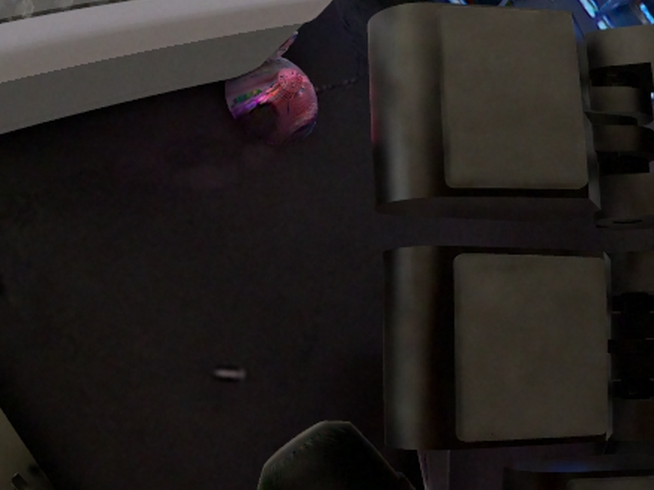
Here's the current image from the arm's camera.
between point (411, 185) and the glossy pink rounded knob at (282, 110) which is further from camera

glossy pink rounded knob at (282, 110)

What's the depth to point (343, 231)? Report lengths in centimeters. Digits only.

19

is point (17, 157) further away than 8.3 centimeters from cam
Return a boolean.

True

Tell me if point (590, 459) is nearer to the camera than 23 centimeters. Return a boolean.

True

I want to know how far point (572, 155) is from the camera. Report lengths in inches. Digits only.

4

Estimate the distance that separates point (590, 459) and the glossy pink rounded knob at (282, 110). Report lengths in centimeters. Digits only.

11

